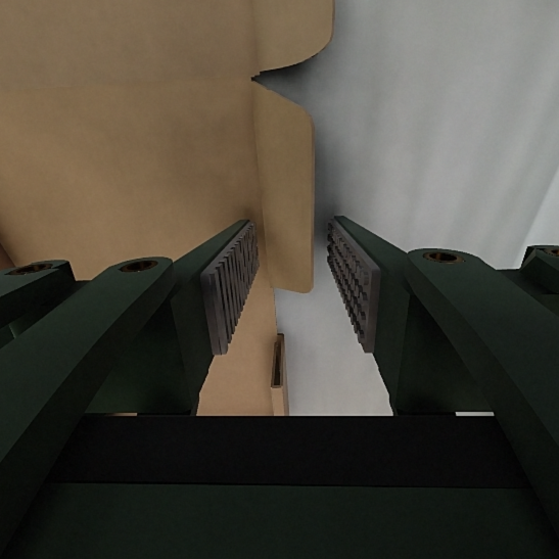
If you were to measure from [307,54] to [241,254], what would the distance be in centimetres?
6.9

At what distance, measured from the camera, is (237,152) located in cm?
10.9

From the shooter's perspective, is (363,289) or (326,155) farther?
(326,155)

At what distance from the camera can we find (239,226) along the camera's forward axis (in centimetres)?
10.2

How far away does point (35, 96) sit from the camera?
0.100 metres

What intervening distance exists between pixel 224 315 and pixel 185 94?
91mm

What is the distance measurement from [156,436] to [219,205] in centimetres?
11.3

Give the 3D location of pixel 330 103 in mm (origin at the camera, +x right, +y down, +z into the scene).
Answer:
(21, -72, 100)

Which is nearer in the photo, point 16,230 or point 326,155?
point 326,155

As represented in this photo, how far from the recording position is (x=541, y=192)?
11.7 cm

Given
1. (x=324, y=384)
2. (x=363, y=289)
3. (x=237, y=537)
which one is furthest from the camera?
(x=324, y=384)

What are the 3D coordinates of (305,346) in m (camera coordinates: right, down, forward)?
(0.018, 0.044, 0.176)

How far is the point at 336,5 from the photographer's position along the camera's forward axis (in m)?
0.084

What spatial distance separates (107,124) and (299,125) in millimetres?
81

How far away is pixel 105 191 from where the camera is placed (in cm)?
12.0

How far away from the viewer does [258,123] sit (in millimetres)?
101

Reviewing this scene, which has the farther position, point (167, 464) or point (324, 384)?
point (324, 384)

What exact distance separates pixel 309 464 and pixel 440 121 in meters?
0.133

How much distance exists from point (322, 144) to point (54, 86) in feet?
0.353

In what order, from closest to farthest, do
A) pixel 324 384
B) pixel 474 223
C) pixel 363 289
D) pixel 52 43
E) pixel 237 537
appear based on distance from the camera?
pixel 237 537 < pixel 363 289 < pixel 52 43 < pixel 474 223 < pixel 324 384

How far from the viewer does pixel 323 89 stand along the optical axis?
0.098m

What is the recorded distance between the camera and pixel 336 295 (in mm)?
153

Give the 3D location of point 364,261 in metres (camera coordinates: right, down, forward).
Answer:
(0.020, -0.005, 0.059)
